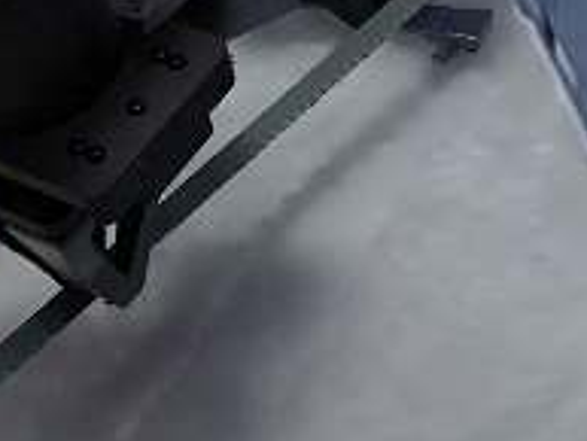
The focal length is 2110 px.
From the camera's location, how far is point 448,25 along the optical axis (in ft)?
2.699

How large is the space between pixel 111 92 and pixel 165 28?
0.089 feet

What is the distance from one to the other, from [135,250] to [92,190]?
0.094 metres

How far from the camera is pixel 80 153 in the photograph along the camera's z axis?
570 mm

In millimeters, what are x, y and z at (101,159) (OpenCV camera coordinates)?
(-51, -16, 568)

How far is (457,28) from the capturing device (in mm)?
818

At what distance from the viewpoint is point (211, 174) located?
2.306 feet

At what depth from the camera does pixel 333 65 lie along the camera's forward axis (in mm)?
748

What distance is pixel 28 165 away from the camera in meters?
0.572

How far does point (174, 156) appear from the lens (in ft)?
1.911

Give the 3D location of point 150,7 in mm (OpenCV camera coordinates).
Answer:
(-40, -60, 596)

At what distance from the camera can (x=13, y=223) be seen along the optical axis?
0.594 metres

